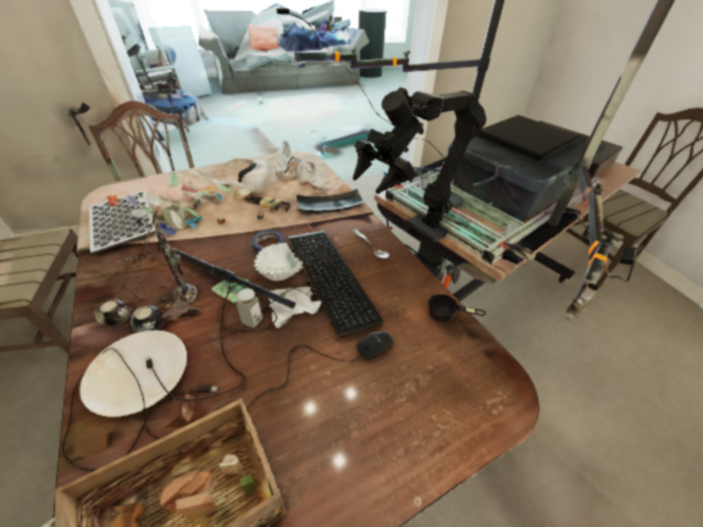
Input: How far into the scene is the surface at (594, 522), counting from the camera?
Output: 123.9 cm
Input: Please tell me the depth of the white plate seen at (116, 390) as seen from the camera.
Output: 78.0 cm
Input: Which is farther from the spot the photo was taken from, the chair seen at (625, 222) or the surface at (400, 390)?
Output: the chair seen at (625, 222)
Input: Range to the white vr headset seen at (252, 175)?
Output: 136.1 cm
